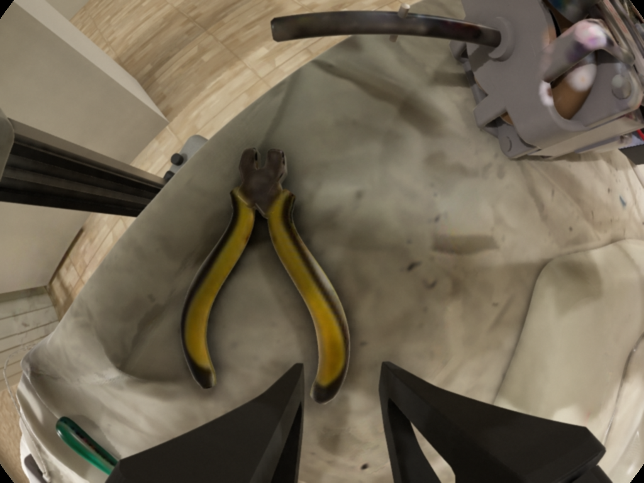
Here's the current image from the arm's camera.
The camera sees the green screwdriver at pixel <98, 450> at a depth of 9.5 centimetres.
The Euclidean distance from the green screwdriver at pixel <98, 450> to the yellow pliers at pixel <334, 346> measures 18.4 centimetres.
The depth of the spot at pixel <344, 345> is 9.7 centimetres.
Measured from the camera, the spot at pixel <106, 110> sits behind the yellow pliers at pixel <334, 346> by 56.5 centimetres.
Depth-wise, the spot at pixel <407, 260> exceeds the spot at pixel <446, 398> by 5.8 centimetres.
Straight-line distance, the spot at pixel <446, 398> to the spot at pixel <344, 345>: 5.2 centimetres.
